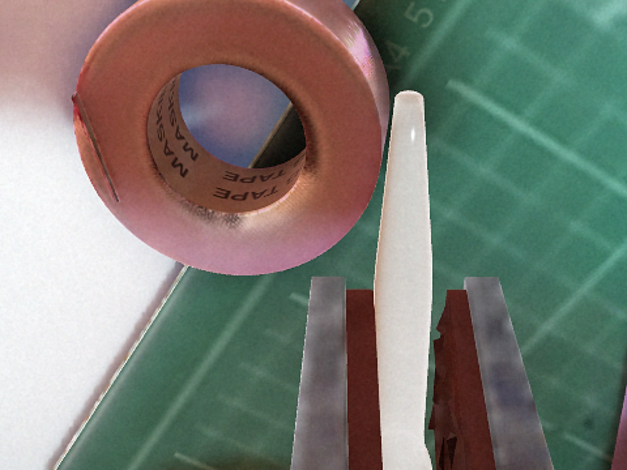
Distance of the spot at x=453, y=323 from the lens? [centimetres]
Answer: 8.8 centimetres
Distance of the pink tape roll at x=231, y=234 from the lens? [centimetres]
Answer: 13.3 centimetres
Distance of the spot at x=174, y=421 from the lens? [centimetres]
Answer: 17.9 centimetres
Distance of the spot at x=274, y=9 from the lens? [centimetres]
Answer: 11.6 centimetres
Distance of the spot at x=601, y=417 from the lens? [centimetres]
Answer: 17.3 centimetres
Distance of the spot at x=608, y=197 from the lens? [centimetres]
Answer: 14.6 centimetres
